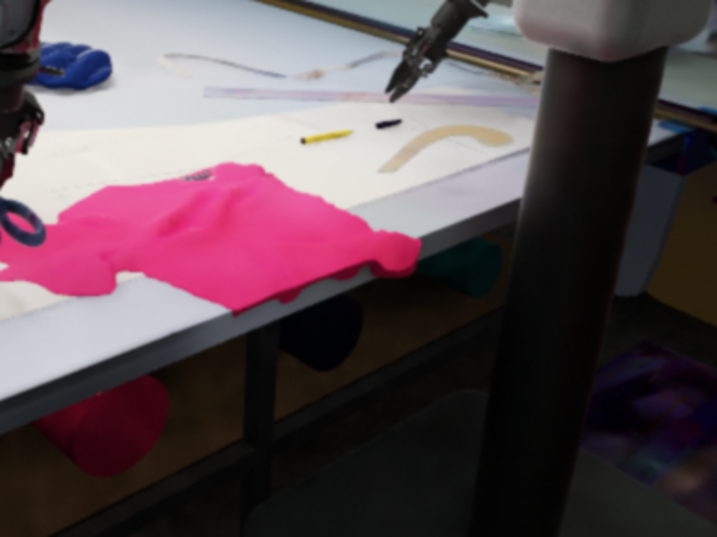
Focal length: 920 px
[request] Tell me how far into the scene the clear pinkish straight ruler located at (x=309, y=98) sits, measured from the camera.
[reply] 1.46 metres
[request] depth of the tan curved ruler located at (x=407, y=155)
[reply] 1.32 metres
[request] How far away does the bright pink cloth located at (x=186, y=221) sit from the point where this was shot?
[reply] 1.04 metres
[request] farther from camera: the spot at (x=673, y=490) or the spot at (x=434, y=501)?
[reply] The spot at (x=673, y=490)
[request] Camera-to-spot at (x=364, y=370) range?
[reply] 1.90 metres
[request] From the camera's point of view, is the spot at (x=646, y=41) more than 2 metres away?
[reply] No
